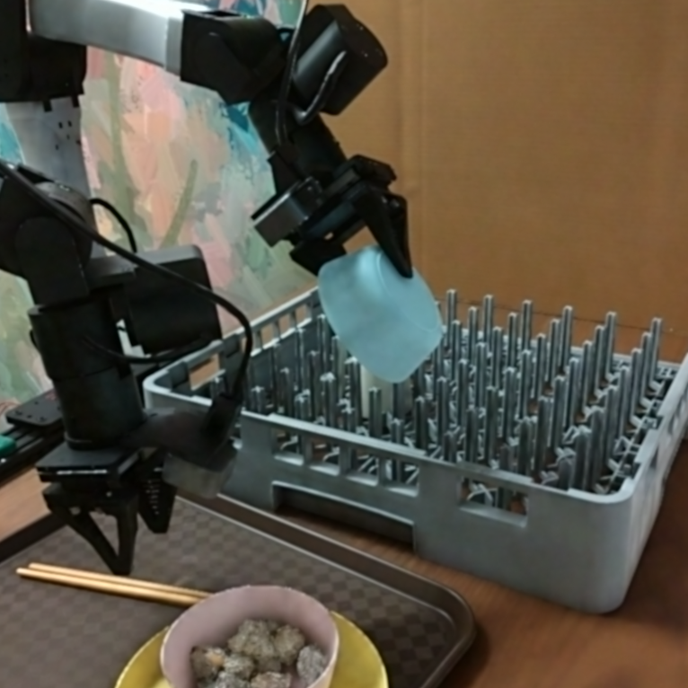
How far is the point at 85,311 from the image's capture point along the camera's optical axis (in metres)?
0.55

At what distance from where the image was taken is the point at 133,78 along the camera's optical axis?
61.92 inches

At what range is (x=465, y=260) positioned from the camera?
1300 millimetres

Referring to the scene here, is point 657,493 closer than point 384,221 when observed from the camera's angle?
No

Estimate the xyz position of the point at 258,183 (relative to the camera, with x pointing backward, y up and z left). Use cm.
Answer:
(-150.5, 29.6, 15.9)

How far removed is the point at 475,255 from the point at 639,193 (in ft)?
0.86

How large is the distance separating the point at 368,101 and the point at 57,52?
57.5 centimetres

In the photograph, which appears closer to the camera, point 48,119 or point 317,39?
point 317,39

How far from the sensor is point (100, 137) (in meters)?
1.67

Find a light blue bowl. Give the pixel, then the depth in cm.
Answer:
(376, 296), 62.6 cm

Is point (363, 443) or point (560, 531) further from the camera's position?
point (363, 443)

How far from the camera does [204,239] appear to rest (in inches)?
63.74

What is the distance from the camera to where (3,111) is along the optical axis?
5.887ft

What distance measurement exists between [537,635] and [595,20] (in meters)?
0.83

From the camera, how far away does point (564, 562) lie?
62.8 cm

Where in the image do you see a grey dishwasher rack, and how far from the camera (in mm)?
(528, 550), 642 mm

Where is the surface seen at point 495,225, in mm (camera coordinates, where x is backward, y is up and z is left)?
(-1255, 182, -234)

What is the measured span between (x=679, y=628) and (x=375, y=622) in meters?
0.23

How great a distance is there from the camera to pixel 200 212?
1.60 metres
